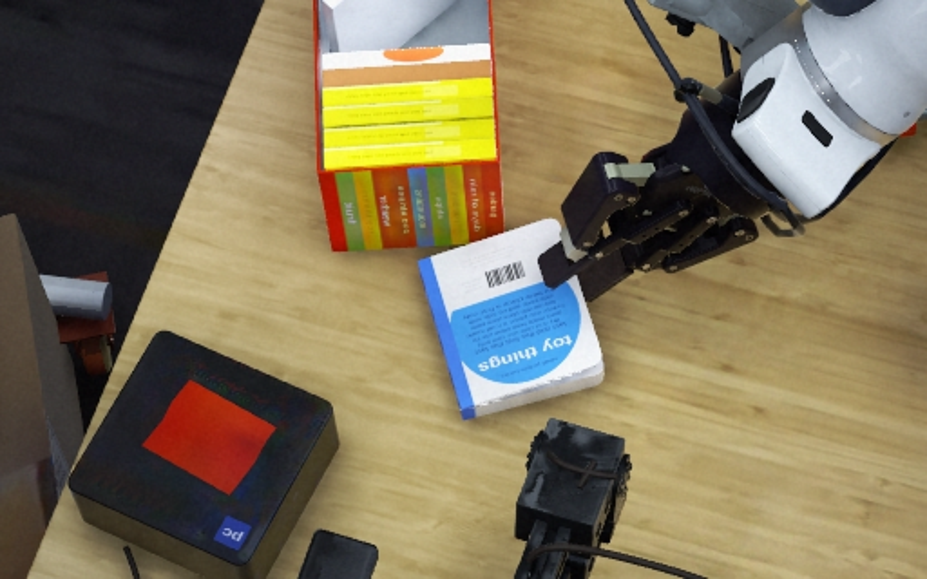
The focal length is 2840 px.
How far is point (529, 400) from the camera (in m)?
1.653
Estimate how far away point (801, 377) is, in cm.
165.6
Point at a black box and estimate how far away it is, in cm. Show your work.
Position in the image: (192, 431)
Opposite edges: (107, 415), (305, 507)
Apparent span = √((305 − 107)² + (507 − 415)²) = 218 px
Actual span ≈ 12.4 cm
Depth = focal length × actual span ÷ apparent span = 2840 × 12.4 ÷ 218 = 161.5 cm
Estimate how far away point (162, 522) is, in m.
1.578
